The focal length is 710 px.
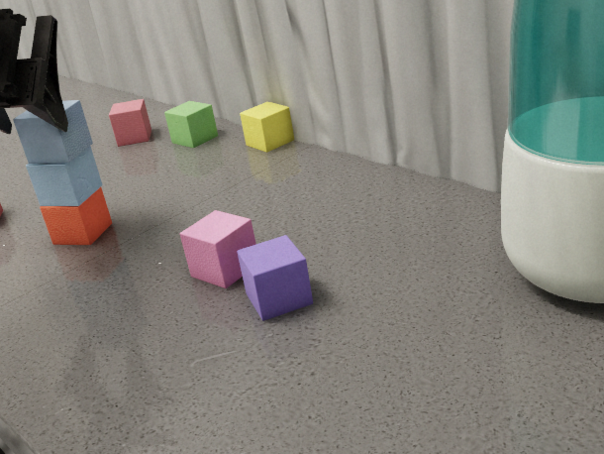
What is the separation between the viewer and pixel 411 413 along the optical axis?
54.3cm

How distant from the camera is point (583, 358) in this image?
0.569m

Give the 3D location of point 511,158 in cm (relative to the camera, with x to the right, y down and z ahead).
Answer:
(17.7, -5.8, 60.4)

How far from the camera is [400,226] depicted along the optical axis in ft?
2.614

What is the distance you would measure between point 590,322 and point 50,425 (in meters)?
0.461

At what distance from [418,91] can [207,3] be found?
409 millimetres

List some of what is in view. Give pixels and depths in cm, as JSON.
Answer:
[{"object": "orange block", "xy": [95, 214], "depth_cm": 87.4}, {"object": "pink block", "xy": [209, 236], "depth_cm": 72.3}, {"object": "yellow block", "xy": [271, 135], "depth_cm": 104.0}, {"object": "green block", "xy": [187, 129], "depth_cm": 109.1}]

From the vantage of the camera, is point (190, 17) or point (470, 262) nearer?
point (470, 262)

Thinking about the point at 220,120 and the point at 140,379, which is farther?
the point at 220,120

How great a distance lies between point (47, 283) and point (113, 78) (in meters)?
0.747

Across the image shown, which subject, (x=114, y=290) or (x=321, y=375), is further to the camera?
(x=114, y=290)

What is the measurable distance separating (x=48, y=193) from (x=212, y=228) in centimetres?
23.7

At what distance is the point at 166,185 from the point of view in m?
0.990

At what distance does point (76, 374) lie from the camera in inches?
25.43

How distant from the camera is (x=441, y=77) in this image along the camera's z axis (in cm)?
82.4

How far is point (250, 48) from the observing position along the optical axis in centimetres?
106.0

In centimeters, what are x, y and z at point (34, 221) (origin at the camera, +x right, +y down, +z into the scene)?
(-35.7, -0.7, 95.1)

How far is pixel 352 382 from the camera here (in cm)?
58.4
